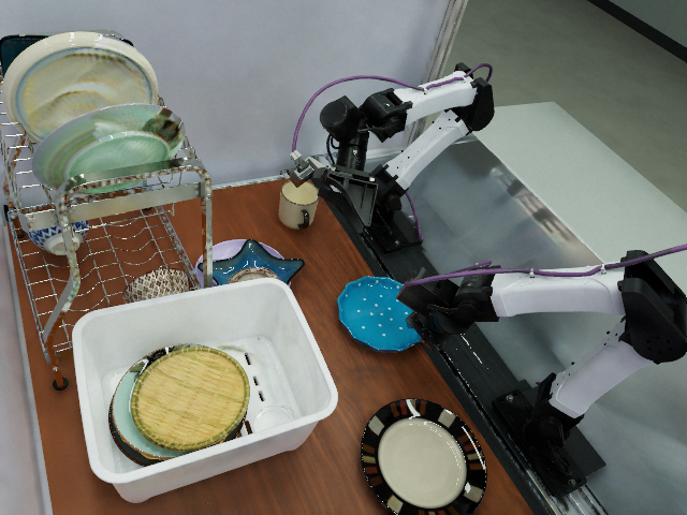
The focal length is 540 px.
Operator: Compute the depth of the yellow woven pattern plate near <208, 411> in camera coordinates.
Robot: 83.9 centimetres
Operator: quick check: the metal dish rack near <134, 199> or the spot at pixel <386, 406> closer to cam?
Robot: the metal dish rack near <134, 199>
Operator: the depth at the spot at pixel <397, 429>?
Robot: 97.3 centimetres
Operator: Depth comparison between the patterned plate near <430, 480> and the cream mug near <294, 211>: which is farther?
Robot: the cream mug
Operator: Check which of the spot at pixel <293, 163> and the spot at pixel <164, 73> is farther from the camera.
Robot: the spot at pixel <293, 163>
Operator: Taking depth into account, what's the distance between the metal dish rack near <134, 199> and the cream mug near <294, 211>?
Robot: 52.7 centimetres
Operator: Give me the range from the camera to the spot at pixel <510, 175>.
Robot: 162.0 centimetres
